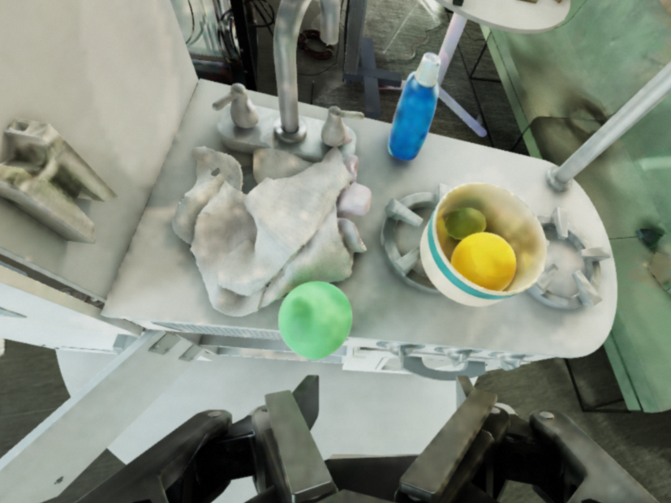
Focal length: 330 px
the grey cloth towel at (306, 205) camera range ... 34.1 cm
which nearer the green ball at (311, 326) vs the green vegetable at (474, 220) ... The green ball
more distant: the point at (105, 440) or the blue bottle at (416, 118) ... The point at (105, 440)
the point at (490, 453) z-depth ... 9.0 cm
